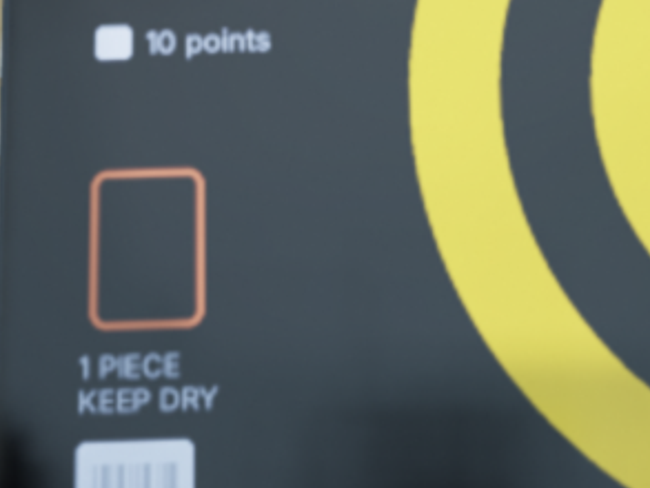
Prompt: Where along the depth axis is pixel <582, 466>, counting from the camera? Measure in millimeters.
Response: Estimated at 123 mm.

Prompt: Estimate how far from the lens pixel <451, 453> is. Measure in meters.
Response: Depth: 0.124 m.

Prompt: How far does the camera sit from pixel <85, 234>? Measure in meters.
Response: 0.130 m, roughly.

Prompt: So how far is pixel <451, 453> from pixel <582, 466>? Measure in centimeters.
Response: Estimated: 1.2 cm.

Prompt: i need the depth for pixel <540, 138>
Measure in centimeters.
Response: The camera is 12.9 cm from pixel <540, 138>.

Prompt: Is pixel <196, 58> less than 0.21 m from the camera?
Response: Yes.

